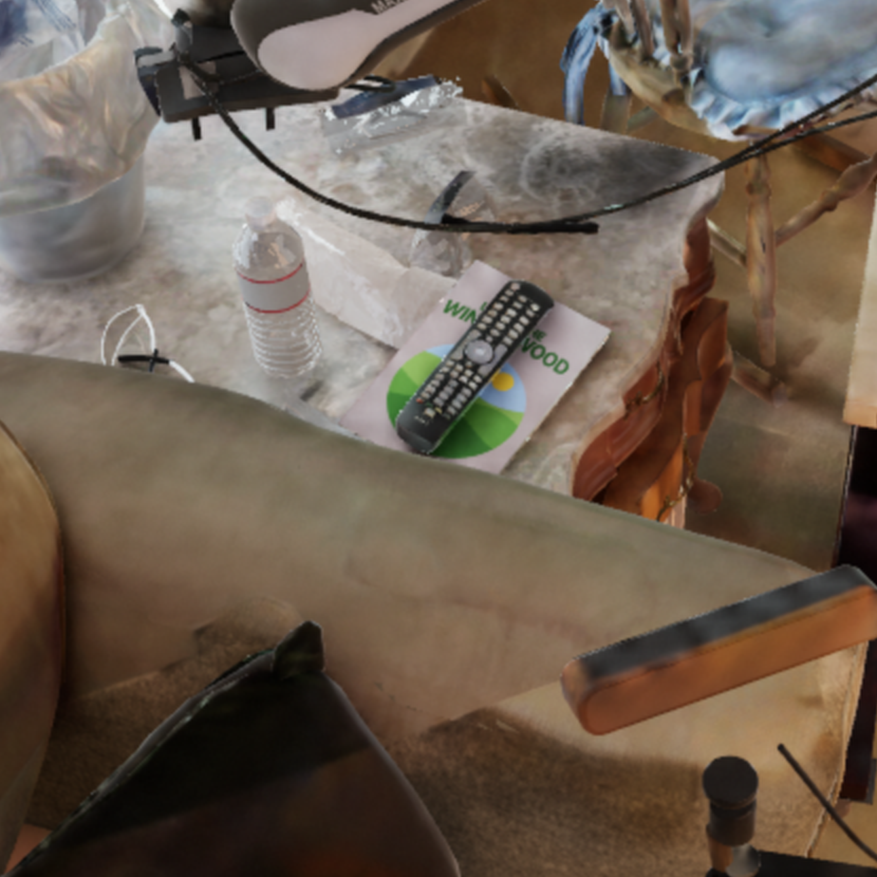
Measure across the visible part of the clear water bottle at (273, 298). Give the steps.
True span ~ 6.4 cm
Edges: (243, 306), (312, 290)
Span in the image = sqrt((312 - 243)**2 + (306 - 290)**2) = 71 px
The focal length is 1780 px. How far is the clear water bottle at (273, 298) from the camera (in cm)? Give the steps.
Depth = focal length * true span / span in the image = 1780 * 6.4 / 71 = 160.5 cm
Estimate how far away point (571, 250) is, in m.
1.78
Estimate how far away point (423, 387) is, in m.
1.61
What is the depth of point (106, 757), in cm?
144.1
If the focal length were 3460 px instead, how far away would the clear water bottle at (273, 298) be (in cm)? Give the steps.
Depth = focal length * true span / span in the image = 3460 * 6.4 / 71 = 311.9 cm
